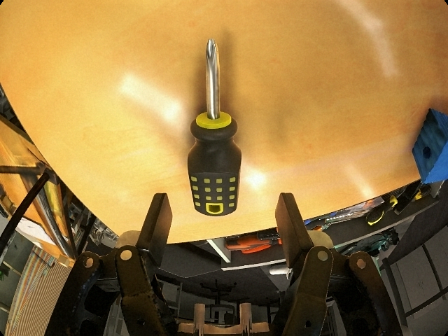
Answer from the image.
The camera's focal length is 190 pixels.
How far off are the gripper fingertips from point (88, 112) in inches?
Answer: 4.1
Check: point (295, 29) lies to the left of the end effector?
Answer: No.
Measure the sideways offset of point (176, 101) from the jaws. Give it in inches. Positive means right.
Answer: -1.1
